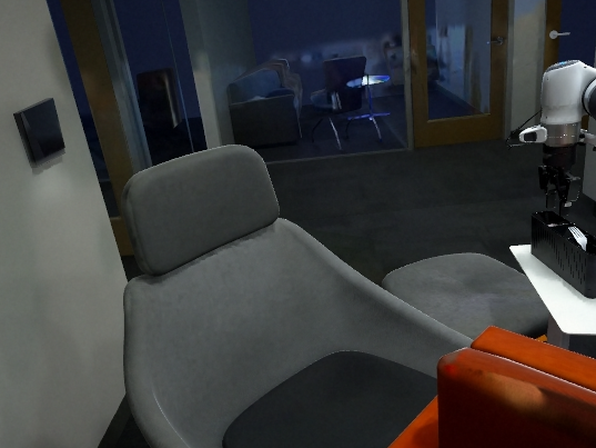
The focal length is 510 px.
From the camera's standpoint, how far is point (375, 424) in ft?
3.82

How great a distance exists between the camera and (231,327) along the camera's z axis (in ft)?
4.35

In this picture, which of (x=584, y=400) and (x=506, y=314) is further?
(x=506, y=314)

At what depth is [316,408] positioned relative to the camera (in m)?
1.28

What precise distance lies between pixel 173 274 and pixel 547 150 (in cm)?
94.5

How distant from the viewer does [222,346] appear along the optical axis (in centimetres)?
131.0

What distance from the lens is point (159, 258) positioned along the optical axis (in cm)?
120.1

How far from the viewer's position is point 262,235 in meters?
1.43

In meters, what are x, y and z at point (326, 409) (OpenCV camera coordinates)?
(0.072, 0.462, 1.264)

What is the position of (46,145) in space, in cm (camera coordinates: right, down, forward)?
(-75.3, -23.6, 155.3)

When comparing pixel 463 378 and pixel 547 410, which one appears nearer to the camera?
pixel 547 410

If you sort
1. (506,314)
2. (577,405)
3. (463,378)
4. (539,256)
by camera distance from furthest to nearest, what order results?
(506,314), (539,256), (463,378), (577,405)

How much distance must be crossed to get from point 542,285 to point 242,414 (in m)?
0.80

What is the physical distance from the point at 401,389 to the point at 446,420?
1.566 ft

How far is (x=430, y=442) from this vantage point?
849 millimetres

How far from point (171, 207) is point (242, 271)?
0.26 meters

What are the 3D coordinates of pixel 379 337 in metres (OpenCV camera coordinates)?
(0.228, 0.318, 1.413)

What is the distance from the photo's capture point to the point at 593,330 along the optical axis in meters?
0.99

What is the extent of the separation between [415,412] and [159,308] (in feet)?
2.12

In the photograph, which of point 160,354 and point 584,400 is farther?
point 160,354

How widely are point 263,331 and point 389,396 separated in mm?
377

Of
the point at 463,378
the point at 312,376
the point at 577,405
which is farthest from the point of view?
the point at 312,376

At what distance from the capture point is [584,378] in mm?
730
